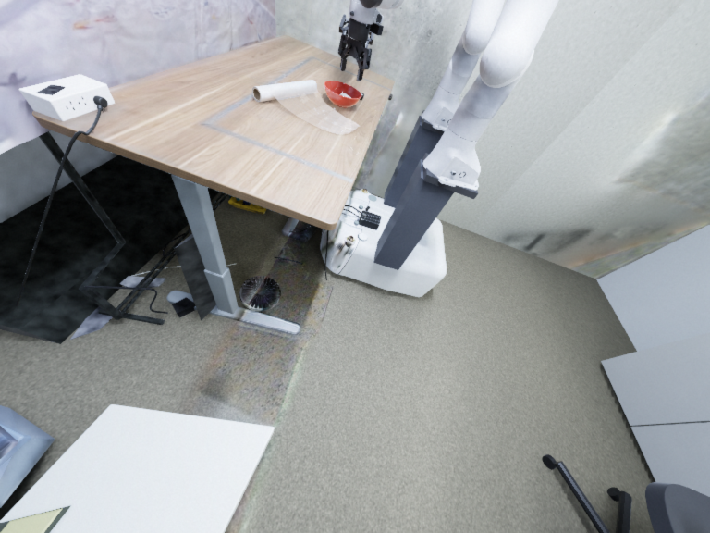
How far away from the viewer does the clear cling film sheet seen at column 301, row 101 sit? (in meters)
0.924 meters
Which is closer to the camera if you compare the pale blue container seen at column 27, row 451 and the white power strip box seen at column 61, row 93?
the white power strip box
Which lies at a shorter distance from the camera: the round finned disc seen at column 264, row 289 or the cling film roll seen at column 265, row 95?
the cling film roll
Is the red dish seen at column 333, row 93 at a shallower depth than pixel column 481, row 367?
yes
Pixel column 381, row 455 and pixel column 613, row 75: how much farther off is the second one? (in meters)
0.263 meters
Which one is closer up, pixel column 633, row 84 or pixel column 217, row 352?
pixel column 217, row 352
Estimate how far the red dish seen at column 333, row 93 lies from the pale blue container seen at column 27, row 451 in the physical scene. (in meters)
1.481 meters
